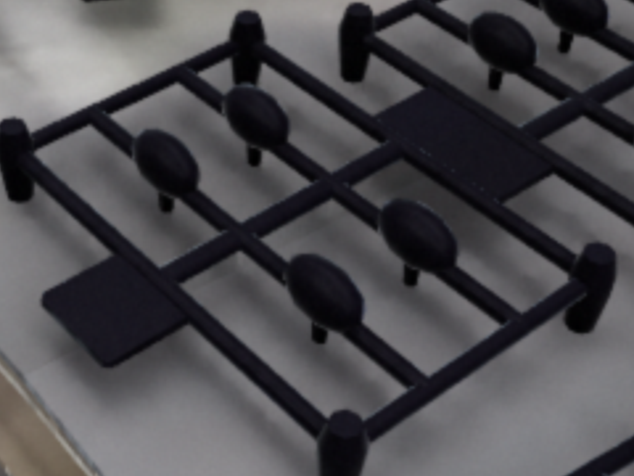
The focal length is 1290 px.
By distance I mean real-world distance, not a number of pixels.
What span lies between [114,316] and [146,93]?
0.134 ft

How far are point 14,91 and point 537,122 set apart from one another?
7.2cm

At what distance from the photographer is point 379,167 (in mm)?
161

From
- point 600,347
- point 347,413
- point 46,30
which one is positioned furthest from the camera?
point 46,30

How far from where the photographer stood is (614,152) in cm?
17.8

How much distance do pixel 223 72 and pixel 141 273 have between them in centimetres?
5.1

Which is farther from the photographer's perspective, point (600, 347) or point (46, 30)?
point (46, 30)

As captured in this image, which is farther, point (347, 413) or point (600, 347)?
point (600, 347)

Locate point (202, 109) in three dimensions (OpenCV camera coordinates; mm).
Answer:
(-16, -18, 180)

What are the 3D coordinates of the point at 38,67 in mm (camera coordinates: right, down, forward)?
(-40, -25, 185)

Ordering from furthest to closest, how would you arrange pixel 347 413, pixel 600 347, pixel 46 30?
pixel 46 30
pixel 600 347
pixel 347 413

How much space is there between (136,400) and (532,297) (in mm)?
49

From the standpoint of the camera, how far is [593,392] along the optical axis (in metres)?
0.146

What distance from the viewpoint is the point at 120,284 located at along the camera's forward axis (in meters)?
0.143

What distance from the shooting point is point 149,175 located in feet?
0.508

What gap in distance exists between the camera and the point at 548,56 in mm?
193

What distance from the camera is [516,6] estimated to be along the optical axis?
20.2 centimetres

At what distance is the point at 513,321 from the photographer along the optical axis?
0.465ft

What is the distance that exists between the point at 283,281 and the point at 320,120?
40 millimetres

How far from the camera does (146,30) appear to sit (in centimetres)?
19.3

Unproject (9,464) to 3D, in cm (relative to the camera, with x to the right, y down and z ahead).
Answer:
(-3.7, 2.7, 15.3)

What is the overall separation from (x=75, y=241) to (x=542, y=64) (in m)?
0.075
